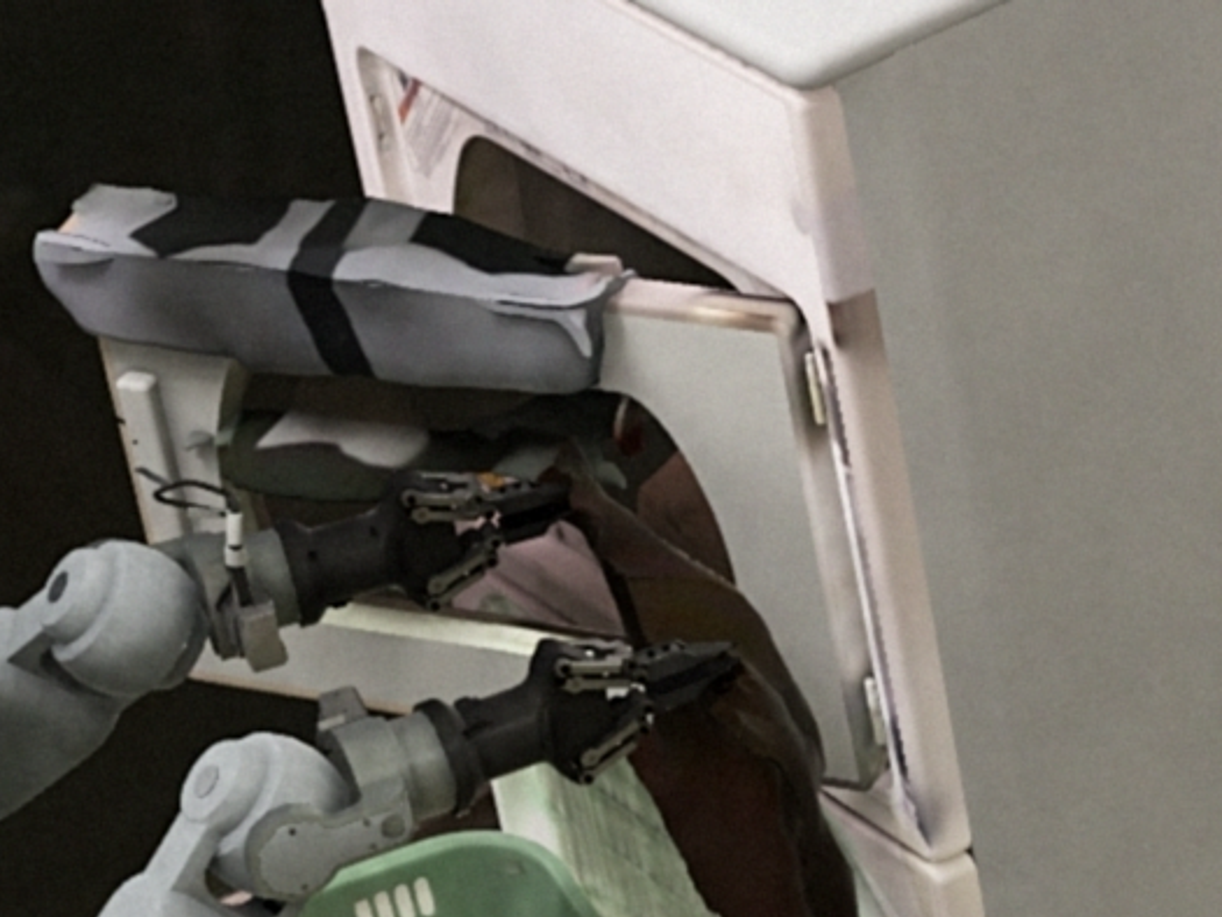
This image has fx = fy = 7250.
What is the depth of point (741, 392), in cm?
461.5
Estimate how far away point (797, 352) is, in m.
4.579
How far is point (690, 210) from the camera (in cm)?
464.5
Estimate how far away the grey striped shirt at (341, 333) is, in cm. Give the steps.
True size ~ 20.6 cm
Edges: (334, 502), (347, 198)
Size in the image = sqrt((347 - 334)**2 + (502 - 198)**2) = 304 px
Distance from the camera = focal length * true size / size in the image = 7250 * 20.6 / 304 = 491.3 cm
